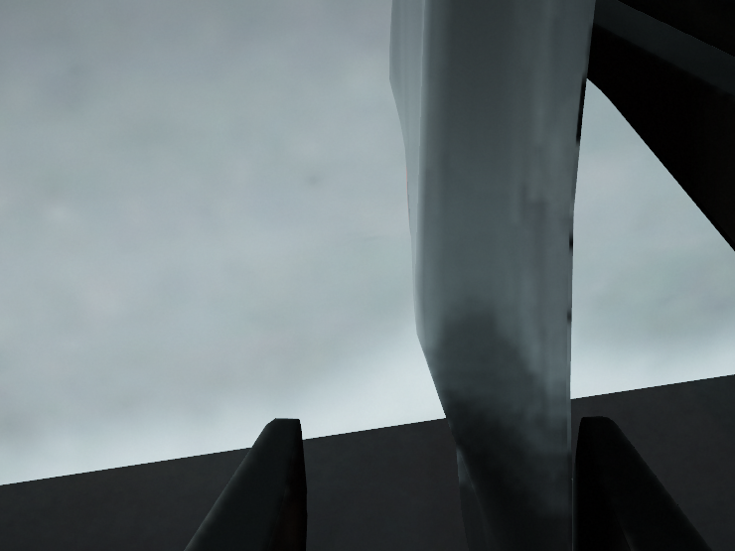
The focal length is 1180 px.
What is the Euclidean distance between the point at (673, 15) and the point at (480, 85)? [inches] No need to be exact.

3 in

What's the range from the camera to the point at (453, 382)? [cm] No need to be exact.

12 cm

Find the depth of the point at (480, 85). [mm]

100 mm

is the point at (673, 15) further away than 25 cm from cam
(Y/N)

N

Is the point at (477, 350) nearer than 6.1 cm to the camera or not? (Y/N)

N

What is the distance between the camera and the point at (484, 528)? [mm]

144 mm

